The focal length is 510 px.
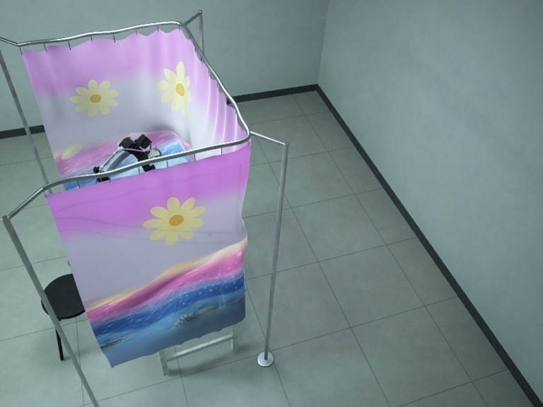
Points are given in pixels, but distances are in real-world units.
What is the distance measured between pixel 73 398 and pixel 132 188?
1.82m

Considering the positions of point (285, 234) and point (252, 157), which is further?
point (252, 157)

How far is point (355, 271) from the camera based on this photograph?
3.90m

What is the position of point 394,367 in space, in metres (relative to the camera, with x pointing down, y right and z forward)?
(1.092, 0.820, 3.371)

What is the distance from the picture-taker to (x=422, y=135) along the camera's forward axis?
383.0 cm

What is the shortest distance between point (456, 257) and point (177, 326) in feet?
7.00

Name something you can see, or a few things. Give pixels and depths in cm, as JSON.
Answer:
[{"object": "booth curtain", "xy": [170, 246], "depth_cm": 226.5}]

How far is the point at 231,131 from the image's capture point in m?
2.35

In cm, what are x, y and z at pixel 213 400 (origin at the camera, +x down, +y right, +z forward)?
(122.5, -35.9, 315.7)

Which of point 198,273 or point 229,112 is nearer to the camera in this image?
point 229,112

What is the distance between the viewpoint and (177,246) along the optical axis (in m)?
2.29

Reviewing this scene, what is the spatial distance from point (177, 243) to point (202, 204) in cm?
22.4

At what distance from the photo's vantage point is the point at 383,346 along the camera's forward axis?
3.47m

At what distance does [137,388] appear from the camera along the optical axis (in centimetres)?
318.1

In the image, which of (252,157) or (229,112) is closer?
(229,112)

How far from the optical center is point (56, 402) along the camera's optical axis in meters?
3.10

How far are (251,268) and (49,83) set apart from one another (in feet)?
6.36

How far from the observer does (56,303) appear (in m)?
3.04
